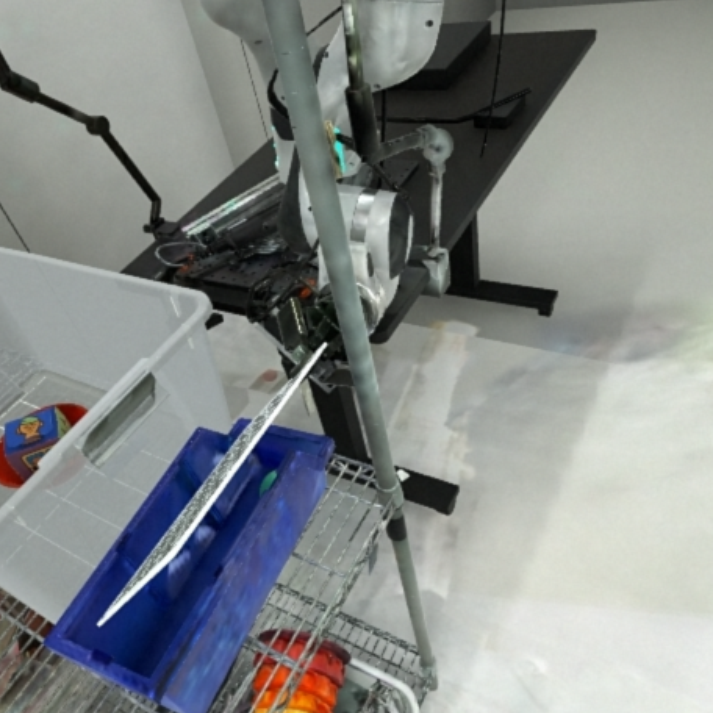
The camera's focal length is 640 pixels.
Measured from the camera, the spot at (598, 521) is 1.52 m away.
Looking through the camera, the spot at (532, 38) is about 1.74 m away.
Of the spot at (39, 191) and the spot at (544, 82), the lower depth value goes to the spot at (544, 82).
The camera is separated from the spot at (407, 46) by 0.74 m.
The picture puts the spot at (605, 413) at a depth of 1.75 m.
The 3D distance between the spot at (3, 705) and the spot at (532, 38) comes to 1.94 m.
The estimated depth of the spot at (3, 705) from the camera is 1.10 m.
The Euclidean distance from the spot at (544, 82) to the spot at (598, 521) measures 1.01 m.
